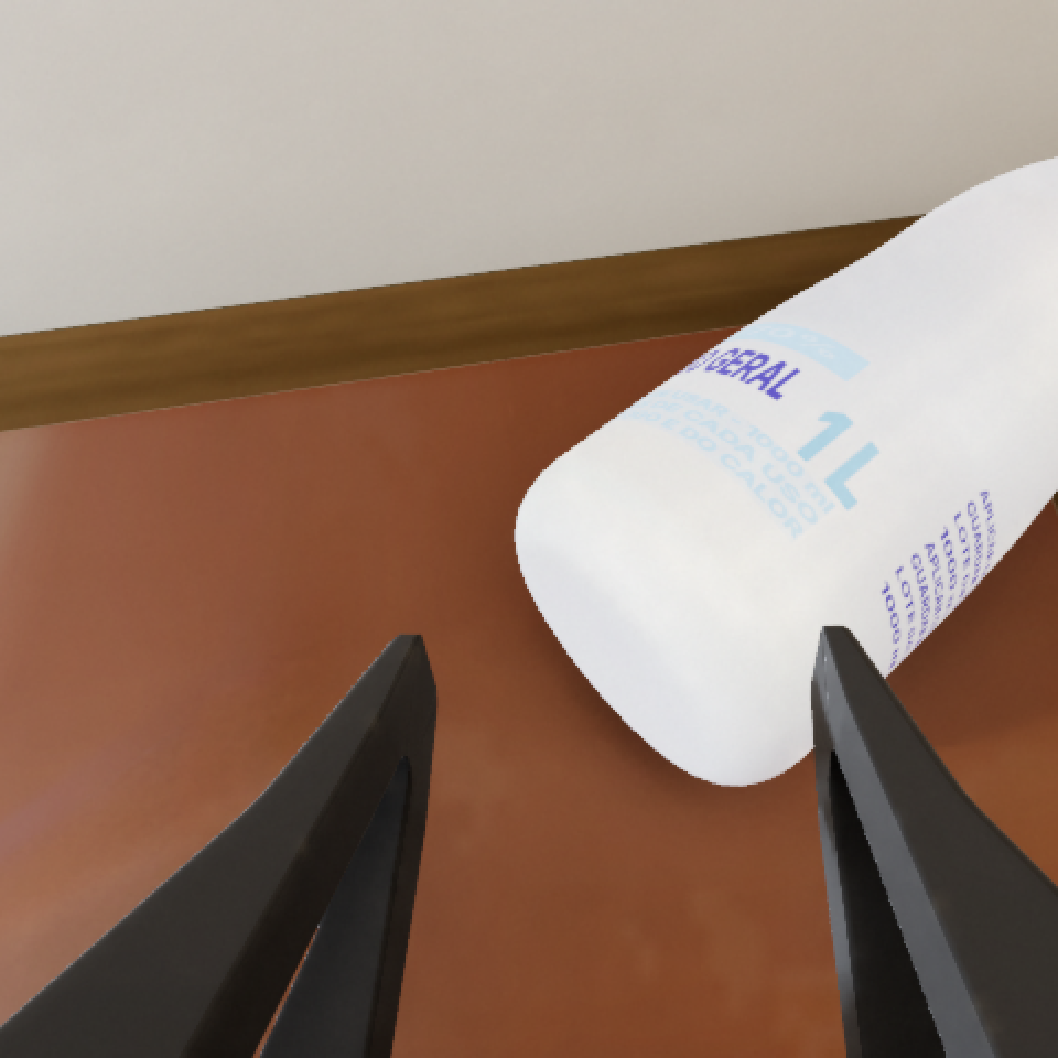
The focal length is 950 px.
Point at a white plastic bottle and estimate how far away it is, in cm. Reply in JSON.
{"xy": [754, 450], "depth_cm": 18.3}
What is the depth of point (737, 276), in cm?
33.7
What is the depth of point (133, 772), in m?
0.250
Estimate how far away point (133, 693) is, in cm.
26.3
